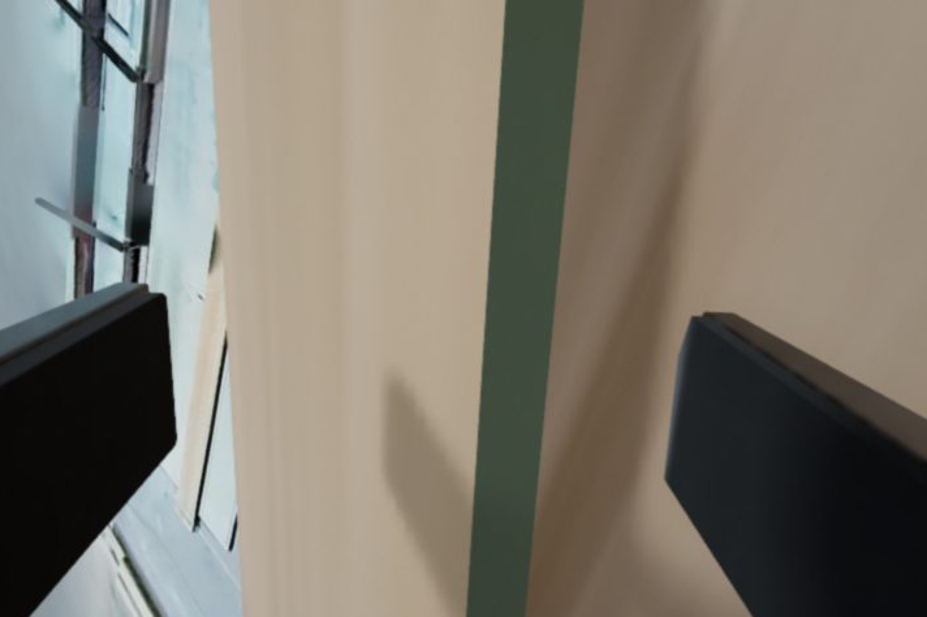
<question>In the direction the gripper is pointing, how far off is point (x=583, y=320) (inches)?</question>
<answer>Roughly 2.5 inches</answer>
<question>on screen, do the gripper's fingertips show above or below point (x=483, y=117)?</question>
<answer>Below</answer>
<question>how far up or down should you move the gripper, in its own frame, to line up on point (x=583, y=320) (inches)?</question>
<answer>0.5 inches down</answer>
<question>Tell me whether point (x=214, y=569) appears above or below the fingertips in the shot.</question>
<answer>Below</answer>
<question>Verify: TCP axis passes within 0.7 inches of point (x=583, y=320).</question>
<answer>No</answer>
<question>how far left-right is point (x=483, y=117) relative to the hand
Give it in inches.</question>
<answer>0.3 inches to the right</answer>
